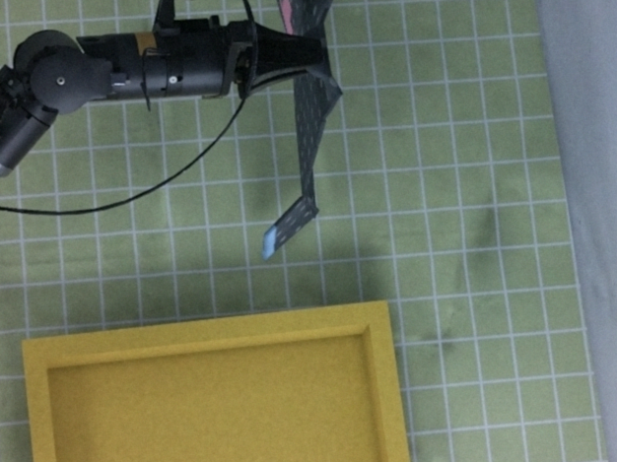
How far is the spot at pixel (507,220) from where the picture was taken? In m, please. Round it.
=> 2.3m
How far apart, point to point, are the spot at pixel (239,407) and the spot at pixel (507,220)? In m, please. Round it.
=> 0.4m
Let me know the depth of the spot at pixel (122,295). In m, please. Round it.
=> 2.3m
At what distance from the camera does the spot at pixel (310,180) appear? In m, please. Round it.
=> 2.3m
